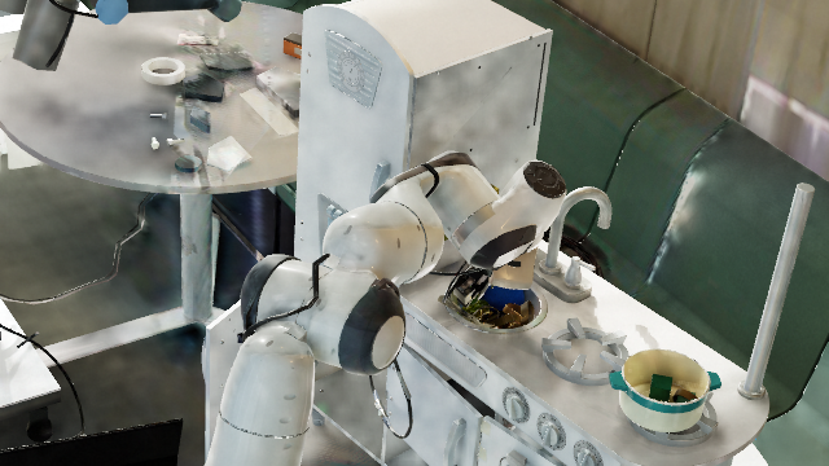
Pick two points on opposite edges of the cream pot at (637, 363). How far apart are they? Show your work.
Real span ≈ 13.0 cm
Opposite edges: (624, 363), (701, 415)
Span in the image = √((701 − 624)² + (415 − 363)²) = 93 px
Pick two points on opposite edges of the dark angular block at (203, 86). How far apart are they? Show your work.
Real span ≈ 10.8 cm
Opposite edges: (182, 83), (225, 90)
Span in the image = √((225 − 182)² + (90 − 83)²) = 44 px
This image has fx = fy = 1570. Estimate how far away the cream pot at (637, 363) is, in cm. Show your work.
Depth = focal length × real span / span in the image = 1570 × 13.0 / 93 = 219.5 cm
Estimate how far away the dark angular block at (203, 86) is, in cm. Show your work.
Depth = focal length × real span / span in the image = 1570 × 10.8 / 44 = 385.4 cm
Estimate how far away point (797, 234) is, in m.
2.188
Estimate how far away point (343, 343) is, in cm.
186.9
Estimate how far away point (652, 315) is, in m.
2.494
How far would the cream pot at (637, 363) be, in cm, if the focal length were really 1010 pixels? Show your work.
Depth = focal length × real span / span in the image = 1010 × 13.0 / 93 = 141.2 cm
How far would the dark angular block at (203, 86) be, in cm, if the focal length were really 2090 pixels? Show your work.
Depth = focal length × real span / span in the image = 2090 × 10.8 / 44 = 513.0 cm
